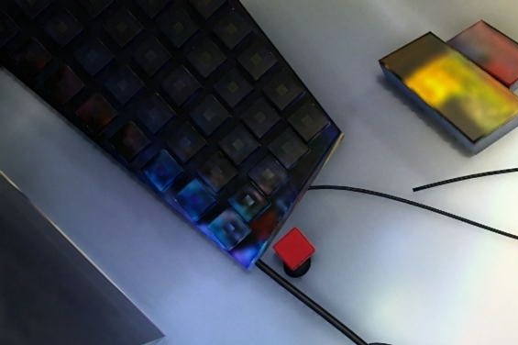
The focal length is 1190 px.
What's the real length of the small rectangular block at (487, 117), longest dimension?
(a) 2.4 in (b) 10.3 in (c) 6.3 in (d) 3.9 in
(a) 2.4 in
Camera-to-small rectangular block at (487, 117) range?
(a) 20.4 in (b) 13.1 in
(a) 20.4 in
